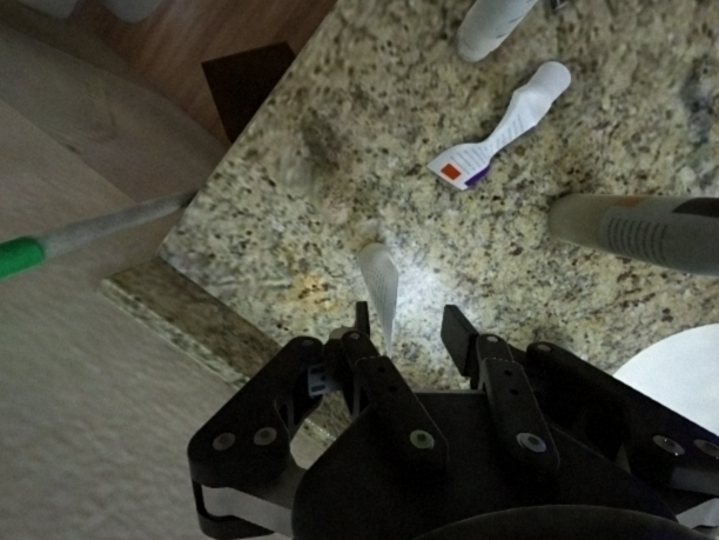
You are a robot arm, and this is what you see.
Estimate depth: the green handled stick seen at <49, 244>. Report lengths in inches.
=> About 7.5 in
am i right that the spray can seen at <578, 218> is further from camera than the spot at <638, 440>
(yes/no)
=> Yes
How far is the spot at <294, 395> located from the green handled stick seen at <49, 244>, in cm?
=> About 20.2 cm
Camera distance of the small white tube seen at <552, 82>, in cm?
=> About 25.7 cm
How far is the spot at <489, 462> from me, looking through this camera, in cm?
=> About 7.1 cm
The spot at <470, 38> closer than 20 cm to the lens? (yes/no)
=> No
